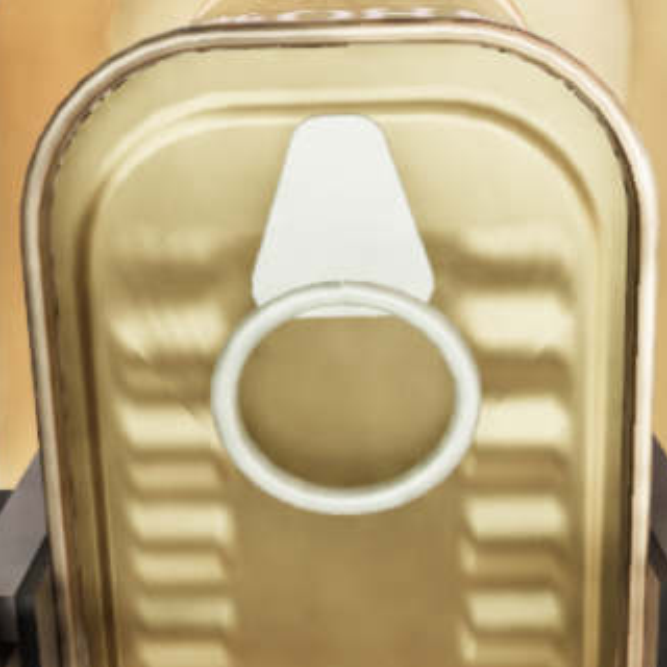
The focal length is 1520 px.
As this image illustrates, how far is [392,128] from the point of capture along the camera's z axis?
11.4 cm

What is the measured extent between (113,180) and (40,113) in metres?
0.132

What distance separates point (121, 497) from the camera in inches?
4.85

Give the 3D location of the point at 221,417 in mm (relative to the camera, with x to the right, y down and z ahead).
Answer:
(-9, 7, 118)

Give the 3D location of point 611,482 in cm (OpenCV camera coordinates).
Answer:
(2.2, 1.2, 12.2)

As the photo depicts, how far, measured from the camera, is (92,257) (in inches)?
4.62

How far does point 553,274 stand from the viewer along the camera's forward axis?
117 mm

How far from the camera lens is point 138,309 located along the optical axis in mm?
119

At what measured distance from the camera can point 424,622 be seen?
126 mm

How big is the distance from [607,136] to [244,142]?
0.089 feet

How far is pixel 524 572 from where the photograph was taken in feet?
0.407

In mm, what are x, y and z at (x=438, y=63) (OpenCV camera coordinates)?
(8, -20, 113)

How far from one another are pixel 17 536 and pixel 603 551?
0.049 metres

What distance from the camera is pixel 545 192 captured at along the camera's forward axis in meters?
0.115

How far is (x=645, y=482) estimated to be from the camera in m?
0.119
